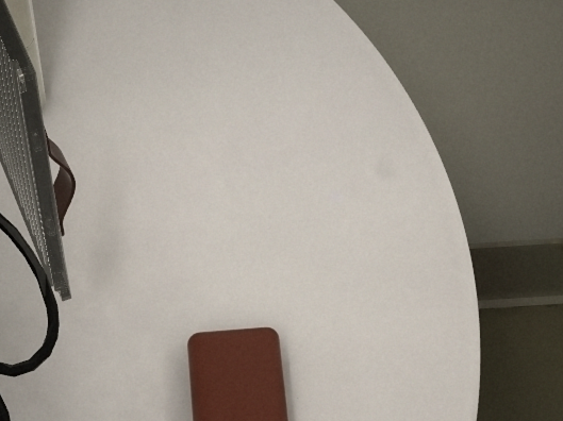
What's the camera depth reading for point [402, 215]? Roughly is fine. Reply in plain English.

Seen from the camera, point [402, 215] lies at a depth of 118 centimeters.

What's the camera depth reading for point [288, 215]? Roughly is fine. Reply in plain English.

Seen from the camera, point [288, 215] lies at a depth of 118 centimeters.

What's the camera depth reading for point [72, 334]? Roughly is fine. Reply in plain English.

Seen from the camera, point [72, 334] lies at a depth of 112 centimeters.

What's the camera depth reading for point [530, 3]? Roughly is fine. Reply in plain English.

Seen from the camera, point [530, 3] lies at a depth of 166 centimeters.

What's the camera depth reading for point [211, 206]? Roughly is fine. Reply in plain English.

Seen from the camera, point [211, 206] lies at a depth of 118 centimeters.

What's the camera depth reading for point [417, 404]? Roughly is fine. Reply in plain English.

Seen from the camera, point [417, 404] lies at a depth of 109 centimeters.

